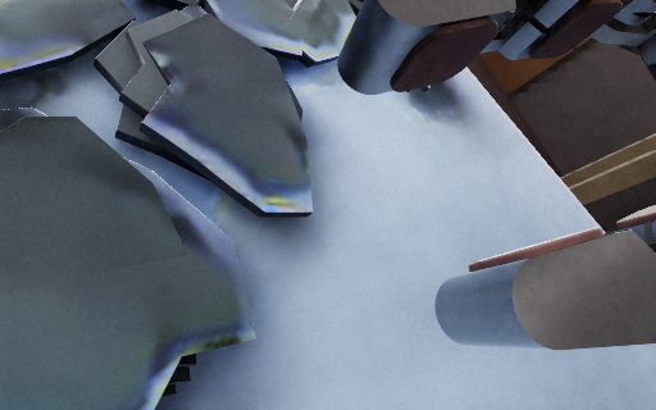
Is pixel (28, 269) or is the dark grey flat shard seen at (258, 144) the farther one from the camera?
The dark grey flat shard seen at (258, 144), it's more distant.
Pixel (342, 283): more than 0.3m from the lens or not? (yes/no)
No
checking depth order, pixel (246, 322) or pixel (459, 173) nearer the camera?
Pixel (246, 322) is closest.
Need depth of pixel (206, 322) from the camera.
I'd estimate 0.102m.
